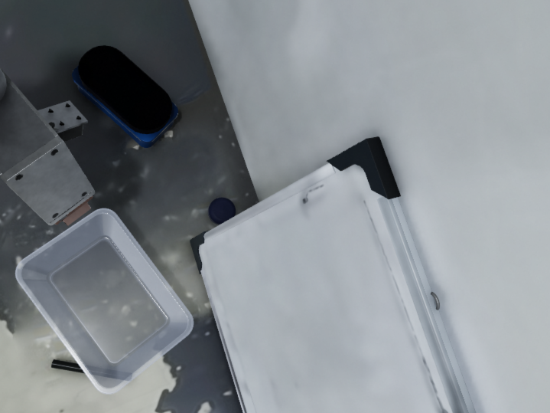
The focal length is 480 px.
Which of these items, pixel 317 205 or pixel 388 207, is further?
pixel 317 205

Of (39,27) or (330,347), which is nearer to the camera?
(330,347)

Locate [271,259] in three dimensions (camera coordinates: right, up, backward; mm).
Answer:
(-4, -48, -436)

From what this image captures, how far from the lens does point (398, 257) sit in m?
0.32

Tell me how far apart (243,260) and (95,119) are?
261 millimetres

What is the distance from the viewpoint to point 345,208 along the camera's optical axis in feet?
1.15

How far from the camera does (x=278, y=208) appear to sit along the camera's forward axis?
41.3cm

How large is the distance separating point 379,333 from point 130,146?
373 millimetres

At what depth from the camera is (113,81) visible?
0.53m

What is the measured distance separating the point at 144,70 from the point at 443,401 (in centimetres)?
49.0

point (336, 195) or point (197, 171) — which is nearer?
point (336, 195)

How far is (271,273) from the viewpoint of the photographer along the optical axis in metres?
0.44

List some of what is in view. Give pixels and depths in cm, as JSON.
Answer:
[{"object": "clear plastic box", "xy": [135, 305], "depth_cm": 53.4}, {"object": "small whiteboard", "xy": [330, 394], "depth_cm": 40.4}, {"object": "board eraser", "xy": [102, 77], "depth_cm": 52.9}]

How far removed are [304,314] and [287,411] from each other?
11.7cm

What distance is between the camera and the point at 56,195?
0.33m

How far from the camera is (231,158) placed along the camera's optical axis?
0.60 meters

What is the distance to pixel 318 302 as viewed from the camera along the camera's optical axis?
393 mm

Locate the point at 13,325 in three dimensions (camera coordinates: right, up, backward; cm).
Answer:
(-28.2, -12.8, -49.5)
